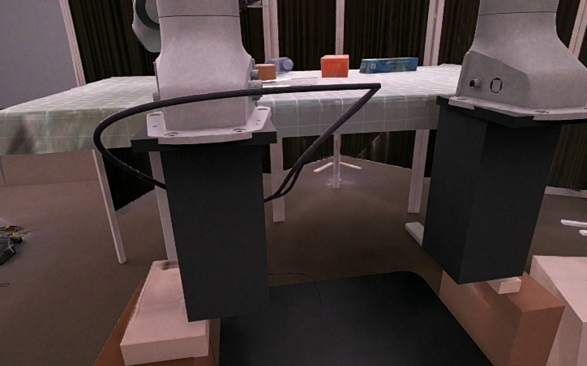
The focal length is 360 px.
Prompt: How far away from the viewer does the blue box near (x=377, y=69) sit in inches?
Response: Looks like 48.9 inches.

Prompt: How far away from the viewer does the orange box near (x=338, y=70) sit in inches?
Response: Looks like 44.9 inches.

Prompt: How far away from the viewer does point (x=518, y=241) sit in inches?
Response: Looks like 26.6 inches.

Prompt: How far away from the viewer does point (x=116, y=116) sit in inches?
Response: Looks like 15.0 inches.

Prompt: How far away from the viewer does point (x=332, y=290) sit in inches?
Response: Looks like 40.3 inches.

